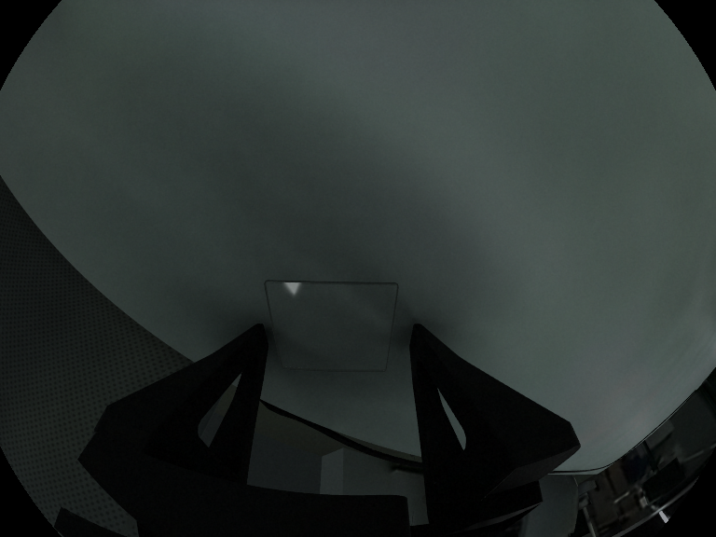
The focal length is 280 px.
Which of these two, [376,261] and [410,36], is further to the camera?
[376,261]

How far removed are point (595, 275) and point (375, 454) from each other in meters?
0.19

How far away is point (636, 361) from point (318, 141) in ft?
1.02

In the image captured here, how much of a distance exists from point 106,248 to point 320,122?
114 millimetres

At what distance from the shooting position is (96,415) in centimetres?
10.2

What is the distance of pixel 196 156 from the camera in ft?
0.25

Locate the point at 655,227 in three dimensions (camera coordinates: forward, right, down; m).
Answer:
(0.089, 0.169, -0.023)

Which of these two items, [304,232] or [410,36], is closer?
[410,36]

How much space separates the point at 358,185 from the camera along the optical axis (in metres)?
0.08

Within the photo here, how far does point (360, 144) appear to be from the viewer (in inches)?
3.06

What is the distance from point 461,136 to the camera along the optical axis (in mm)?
76

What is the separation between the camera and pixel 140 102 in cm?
6.4

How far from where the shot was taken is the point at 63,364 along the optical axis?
112 mm

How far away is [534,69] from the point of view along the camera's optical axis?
0.06 meters

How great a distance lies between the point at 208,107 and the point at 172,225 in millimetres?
46

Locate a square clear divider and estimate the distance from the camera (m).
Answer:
[299, 315], 0.107 m

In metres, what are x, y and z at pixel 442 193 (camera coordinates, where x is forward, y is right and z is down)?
(0.086, 0.028, -0.025)

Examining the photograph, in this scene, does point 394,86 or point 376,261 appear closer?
point 394,86
